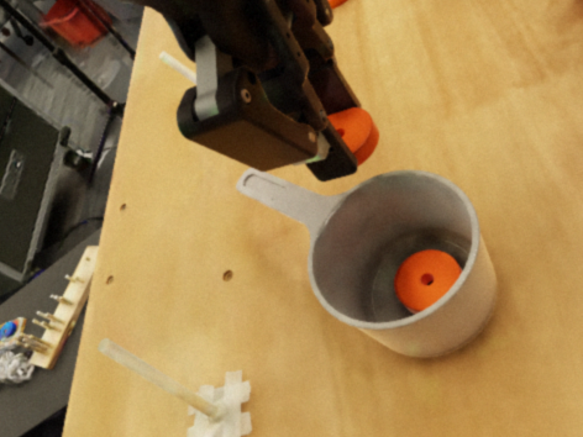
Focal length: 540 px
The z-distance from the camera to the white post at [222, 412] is 330 mm.
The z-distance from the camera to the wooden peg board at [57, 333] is 858 mm.
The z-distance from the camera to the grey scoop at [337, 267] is 304 mm.
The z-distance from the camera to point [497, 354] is 272 mm.
